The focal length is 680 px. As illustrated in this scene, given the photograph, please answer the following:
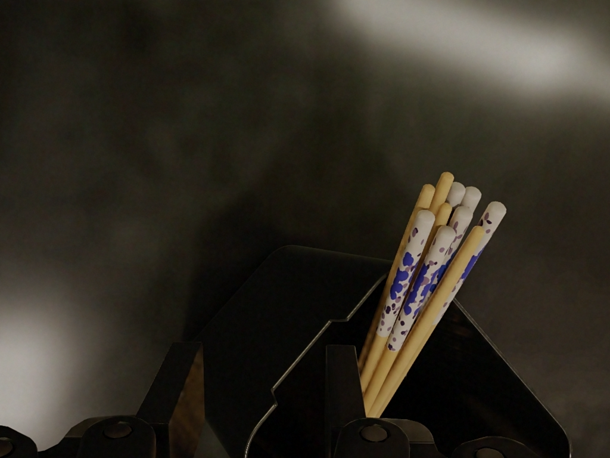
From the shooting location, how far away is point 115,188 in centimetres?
34.1

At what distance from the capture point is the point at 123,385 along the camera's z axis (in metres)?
0.353

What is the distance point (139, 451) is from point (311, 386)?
29.8 centimetres

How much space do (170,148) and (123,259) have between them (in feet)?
0.202

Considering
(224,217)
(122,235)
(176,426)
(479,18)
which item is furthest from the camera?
(479,18)

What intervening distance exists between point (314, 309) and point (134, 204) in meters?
0.119

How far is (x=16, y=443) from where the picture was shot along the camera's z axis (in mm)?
109

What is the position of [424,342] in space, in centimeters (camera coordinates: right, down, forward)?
(5.3, 5.1, 30.4)

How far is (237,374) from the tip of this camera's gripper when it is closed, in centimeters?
13.4

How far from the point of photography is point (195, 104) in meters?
0.354

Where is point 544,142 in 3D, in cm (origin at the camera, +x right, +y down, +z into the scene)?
(16.2, -5.9, 45.9)

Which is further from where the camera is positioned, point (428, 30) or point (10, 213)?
point (428, 30)

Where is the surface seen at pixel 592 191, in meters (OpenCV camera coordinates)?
(0.205, -0.027, 0.483)

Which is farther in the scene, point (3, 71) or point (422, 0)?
point (422, 0)

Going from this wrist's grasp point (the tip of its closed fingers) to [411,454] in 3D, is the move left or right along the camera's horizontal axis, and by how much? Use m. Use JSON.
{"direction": "right", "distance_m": 0.028}

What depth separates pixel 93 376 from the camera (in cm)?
34.6

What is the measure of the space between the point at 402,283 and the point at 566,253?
27.0cm

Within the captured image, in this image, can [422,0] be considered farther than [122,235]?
Yes

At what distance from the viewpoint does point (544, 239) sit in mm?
469

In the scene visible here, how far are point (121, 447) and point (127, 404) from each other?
0.261 metres

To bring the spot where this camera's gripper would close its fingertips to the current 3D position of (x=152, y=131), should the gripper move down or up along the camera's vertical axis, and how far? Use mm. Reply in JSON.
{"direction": "up", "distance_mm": 86}

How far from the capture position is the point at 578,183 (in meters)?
0.477

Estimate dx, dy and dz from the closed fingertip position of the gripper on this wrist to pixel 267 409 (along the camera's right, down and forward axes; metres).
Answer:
(-0.004, 0.031, 0.089)

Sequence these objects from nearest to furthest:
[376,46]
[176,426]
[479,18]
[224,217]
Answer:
[176,426] → [224,217] → [376,46] → [479,18]

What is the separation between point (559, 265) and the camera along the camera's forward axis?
1.566ft

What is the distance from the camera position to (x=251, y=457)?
318 millimetres
